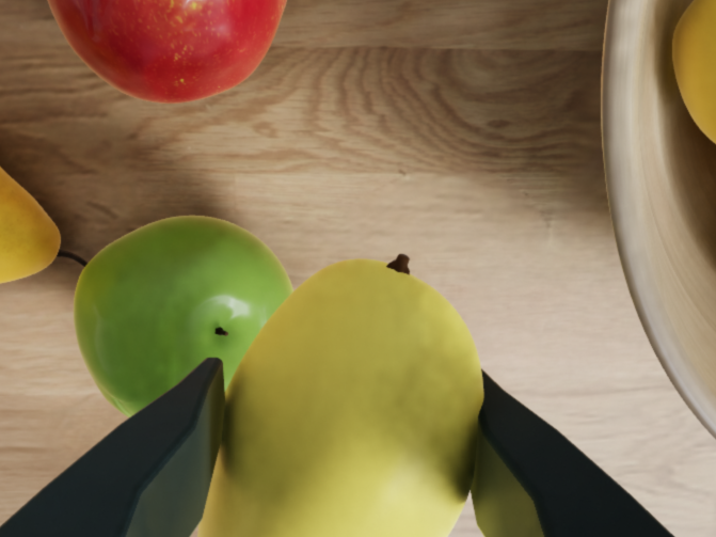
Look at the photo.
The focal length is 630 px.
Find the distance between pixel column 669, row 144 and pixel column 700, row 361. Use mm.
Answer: 84 mm.
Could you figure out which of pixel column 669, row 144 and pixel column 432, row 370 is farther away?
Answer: Pixel column 669, row 144.
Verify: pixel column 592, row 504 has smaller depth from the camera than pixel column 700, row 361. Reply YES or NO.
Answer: YES.
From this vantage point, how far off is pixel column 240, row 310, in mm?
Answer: 217 mm.
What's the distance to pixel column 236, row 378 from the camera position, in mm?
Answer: 142 mm.
